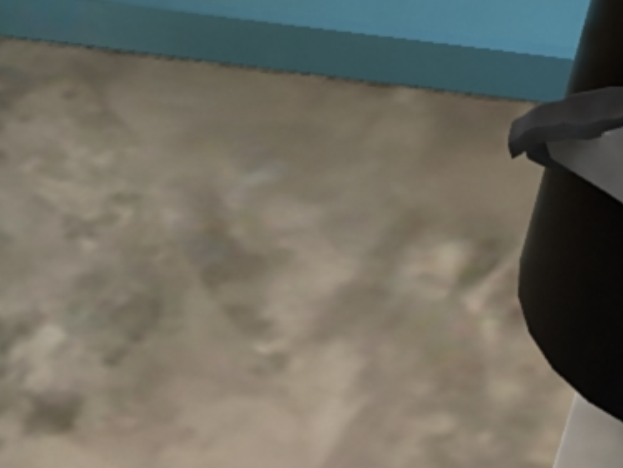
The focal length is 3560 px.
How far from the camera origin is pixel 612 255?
1.482 feet

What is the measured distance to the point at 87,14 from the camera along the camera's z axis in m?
1.621

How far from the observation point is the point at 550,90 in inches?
61.82

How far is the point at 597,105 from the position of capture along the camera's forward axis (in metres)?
0.427

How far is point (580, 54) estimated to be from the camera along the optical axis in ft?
1.483

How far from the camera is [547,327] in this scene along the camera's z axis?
47.0 cm

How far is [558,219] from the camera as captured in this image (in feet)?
1.512

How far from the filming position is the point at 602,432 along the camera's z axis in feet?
1.608

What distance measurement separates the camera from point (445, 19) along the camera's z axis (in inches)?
62.03

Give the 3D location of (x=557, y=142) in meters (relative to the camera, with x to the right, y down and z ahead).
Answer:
(0.030, -0.011, 0.436)
